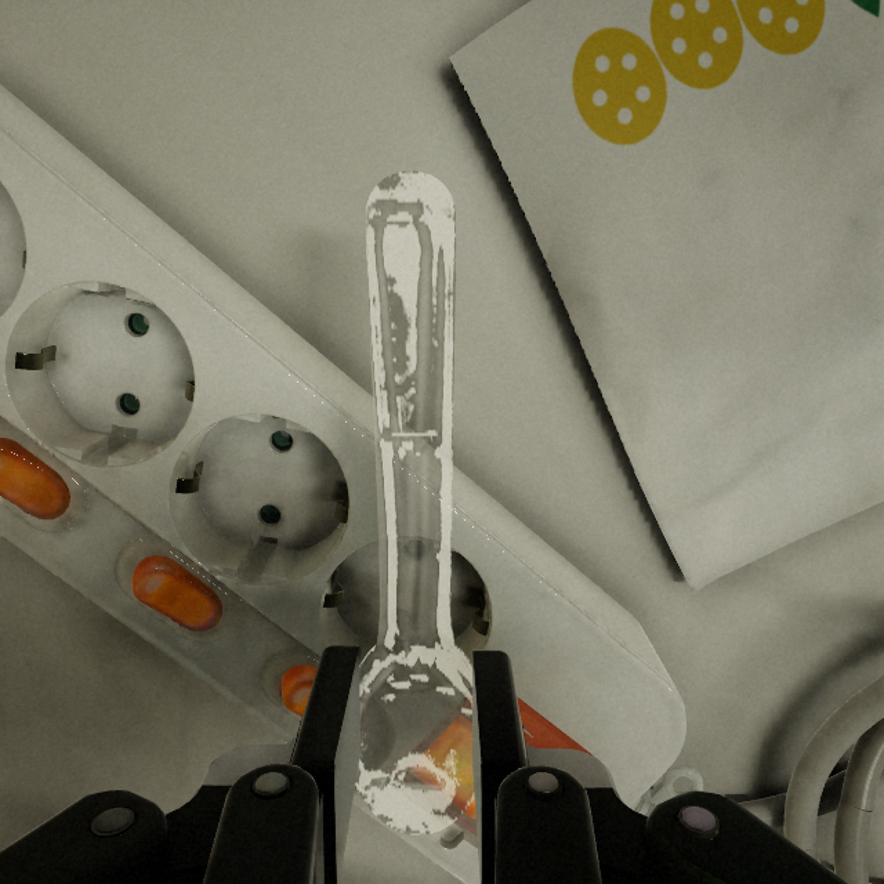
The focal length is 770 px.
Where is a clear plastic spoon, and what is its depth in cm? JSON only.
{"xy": [394, 772], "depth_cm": 14.7}
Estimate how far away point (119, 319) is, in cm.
17.4
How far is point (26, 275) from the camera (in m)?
0.15
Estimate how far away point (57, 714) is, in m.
0.22
